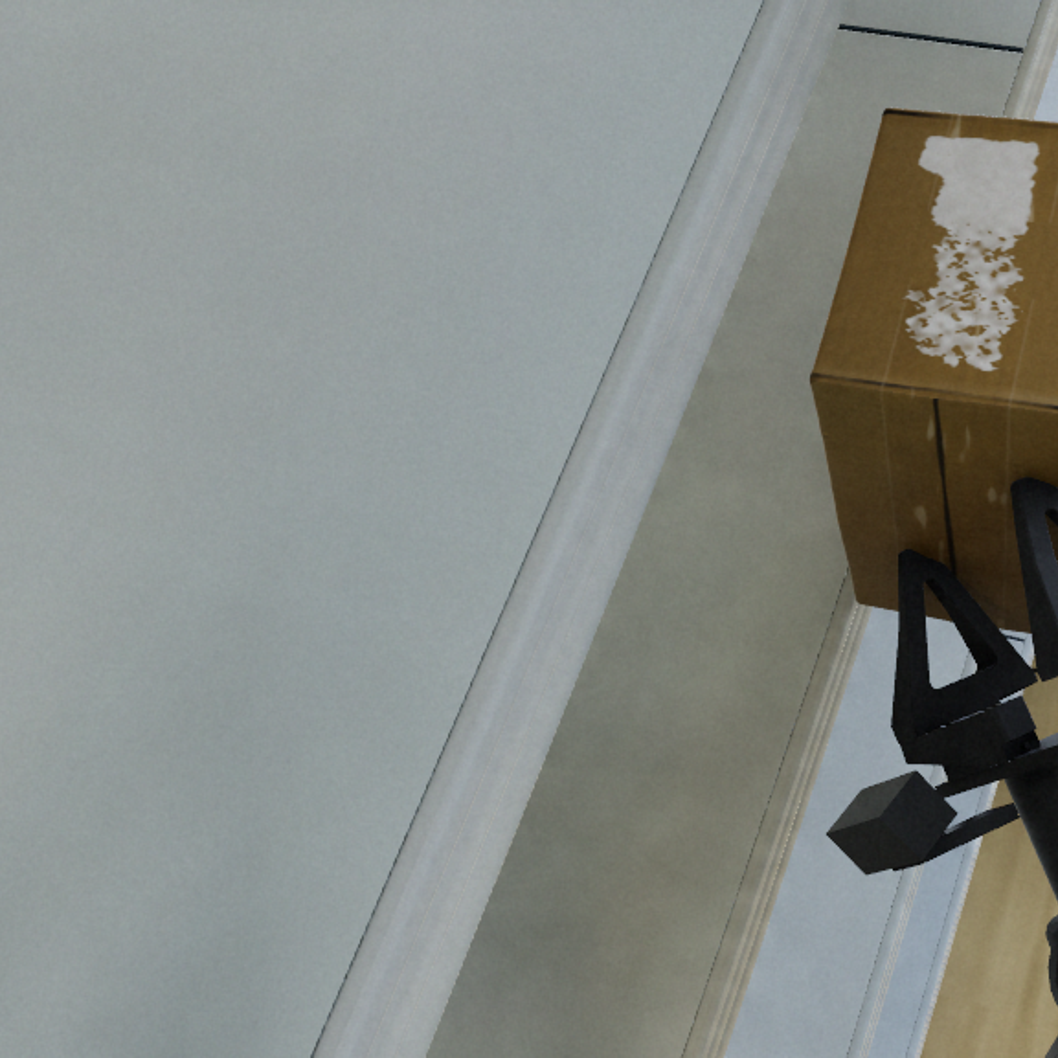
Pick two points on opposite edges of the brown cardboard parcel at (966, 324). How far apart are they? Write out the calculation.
True span ~ 18.3 cm
Endpoints: (941, 562), (990, 115)
Apparent span = sqrt((990 - 941)**2 + (562 - 115)**2) = 450 px
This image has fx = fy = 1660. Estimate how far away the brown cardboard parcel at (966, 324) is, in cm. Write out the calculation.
Distance from the camera = focal length * true span / apparent span = 1660 * 18.3 / 450 = 67.5 cm
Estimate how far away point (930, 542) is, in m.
0.696
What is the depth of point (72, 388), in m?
0.499
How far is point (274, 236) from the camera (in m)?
0.512
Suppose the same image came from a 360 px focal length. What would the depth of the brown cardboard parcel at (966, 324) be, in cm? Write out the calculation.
Distance from the camera = focal length * true span / apparent span = 360 * 18.3 / 450 = 14.6 cm
